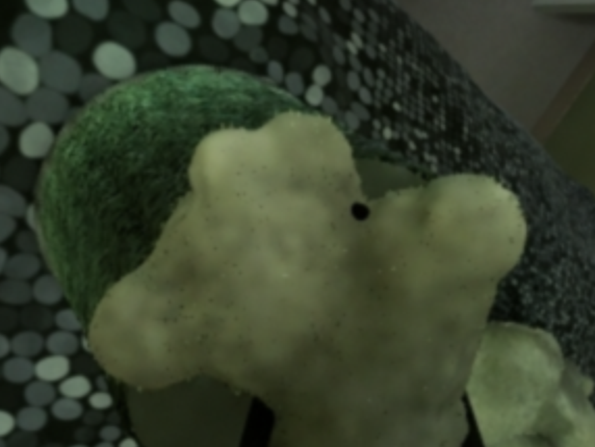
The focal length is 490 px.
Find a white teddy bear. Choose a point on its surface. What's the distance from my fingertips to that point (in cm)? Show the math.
Where the fingertips would meet: pixel (359, 404), depth ≈ 14.8 cm
White teddy bear: pixel (342, 391), depth ≈ 10.8 cm
Ahead = object depth - fingertip depth = 10.8 - 14.8 = -4.0 cm
Right of the fingertips ≈ -0.5 cm
Down from the fingertips ≈ -1.7 cm
Straight-line distance = √(ahead² + right² + down²) = √((-4.0)² + (-0.5)² + (-1.7)²) = 4.4 cm
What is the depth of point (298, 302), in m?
0.100
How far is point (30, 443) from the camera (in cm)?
49.5
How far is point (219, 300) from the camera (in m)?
0.097
